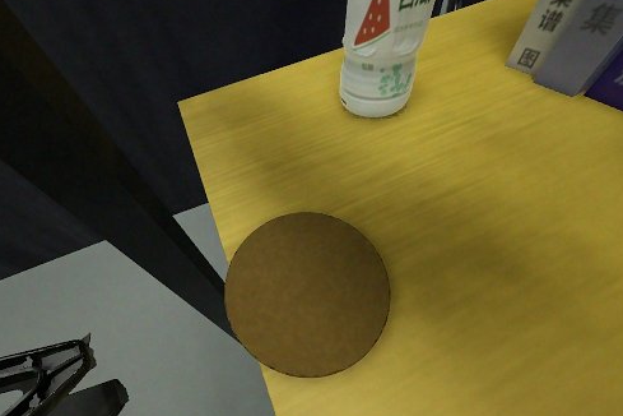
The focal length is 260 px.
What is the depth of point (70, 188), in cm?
21.6
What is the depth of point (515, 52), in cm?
26.7
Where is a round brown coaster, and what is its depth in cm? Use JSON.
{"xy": [321, 297], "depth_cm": 15.2}
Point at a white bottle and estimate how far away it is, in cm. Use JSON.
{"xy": [395, 32], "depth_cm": 19.0}
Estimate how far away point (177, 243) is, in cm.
32.7
